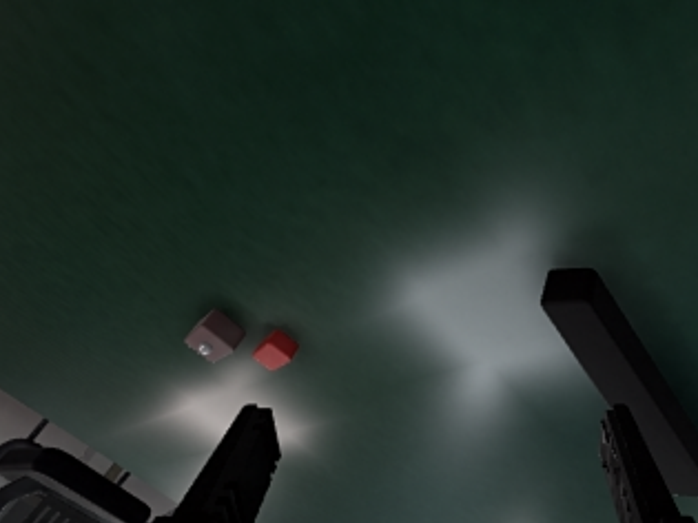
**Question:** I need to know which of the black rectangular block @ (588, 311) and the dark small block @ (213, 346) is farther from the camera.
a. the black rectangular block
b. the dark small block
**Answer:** b.

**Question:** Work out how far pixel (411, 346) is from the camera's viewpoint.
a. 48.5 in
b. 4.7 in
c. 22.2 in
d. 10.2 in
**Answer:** d.

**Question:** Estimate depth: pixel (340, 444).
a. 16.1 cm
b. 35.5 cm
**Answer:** b.

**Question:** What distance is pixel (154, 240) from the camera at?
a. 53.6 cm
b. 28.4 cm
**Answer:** b.

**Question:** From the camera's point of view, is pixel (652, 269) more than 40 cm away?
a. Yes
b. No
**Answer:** b.

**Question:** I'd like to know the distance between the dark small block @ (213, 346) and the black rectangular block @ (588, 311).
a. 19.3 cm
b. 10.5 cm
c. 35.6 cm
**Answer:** a.

